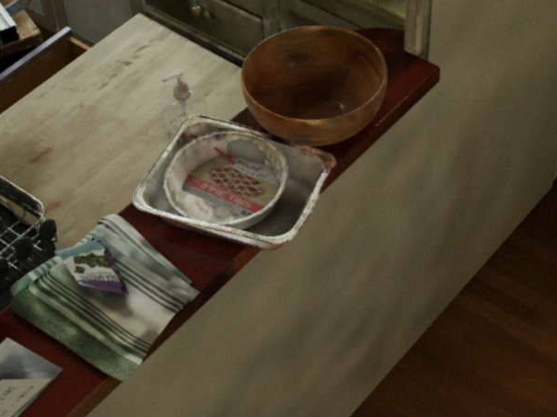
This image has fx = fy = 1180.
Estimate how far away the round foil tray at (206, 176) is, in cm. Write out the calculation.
Actual span ≈ 23.0 cm
Opposite edges: (167, 164), (283, 189)
Apparent span = √((283 − 167)² + (189 − 164)²) = 119 px
Distance from the camera = focal length × actual span / apparent span = 1180 × 23.0 / 119 = 228.1 cm
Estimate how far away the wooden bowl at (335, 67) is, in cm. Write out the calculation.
Actual span ≈ 28.4 cm
Opposite edges: (241, 86), (386, 86)
Apparent span = 386 − 241 = 145 px
Distance from the camera = focal length × actual span / apparent span = 1180 × 28.4 / 145 = 231.1 cm
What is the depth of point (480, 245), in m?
3.386
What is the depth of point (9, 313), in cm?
205.8
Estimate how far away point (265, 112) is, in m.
2.186
